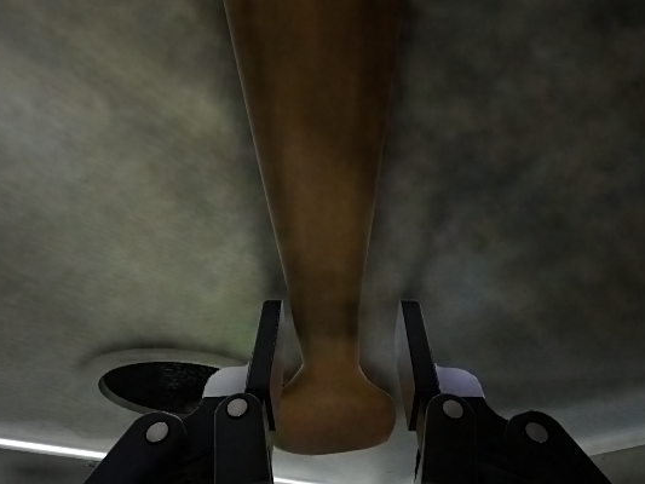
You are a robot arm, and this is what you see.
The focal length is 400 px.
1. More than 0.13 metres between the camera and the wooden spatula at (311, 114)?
no
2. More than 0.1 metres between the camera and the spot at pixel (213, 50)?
no
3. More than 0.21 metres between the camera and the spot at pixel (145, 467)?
no
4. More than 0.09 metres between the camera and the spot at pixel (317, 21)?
no
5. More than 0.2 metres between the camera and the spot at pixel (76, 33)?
no
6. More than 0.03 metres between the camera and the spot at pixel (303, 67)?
yes
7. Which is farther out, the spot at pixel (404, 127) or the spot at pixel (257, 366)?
The spot at pixel (257, 366), by depth.
